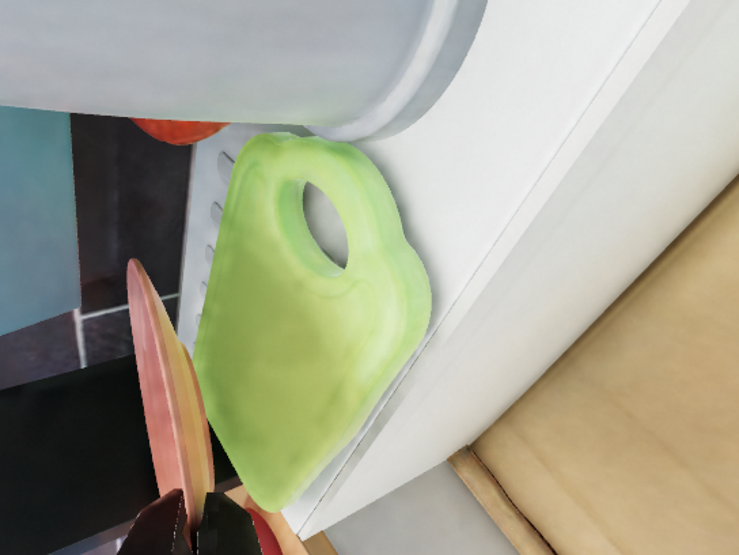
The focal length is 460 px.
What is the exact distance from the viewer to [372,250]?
0.099 meters

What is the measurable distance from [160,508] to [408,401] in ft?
0.216

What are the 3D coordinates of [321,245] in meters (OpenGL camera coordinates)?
(-0.015, 0.007, -0.127)

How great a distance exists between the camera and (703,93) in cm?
10.0

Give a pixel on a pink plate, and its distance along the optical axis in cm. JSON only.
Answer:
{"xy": [169, 357], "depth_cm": 8.6}

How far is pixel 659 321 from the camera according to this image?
0.175m

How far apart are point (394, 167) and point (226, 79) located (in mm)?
45

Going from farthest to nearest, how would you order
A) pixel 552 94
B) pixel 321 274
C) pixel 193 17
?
pixel 321 274 > pixel 552 94 > pixel 193 17

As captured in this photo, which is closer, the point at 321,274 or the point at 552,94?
the point at 552,94

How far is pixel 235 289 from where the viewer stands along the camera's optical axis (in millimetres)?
142

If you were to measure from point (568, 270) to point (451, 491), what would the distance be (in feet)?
0.438

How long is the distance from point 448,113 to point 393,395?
0.063m

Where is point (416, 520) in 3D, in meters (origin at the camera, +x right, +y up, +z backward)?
(0.018, -0.106, -0.195)

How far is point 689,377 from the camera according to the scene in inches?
6.61

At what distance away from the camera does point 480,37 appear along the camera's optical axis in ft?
0.299

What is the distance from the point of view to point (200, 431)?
3.81 inches

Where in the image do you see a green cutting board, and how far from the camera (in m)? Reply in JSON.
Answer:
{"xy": [313, 366], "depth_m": 0.120}

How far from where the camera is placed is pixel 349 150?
0.107 m
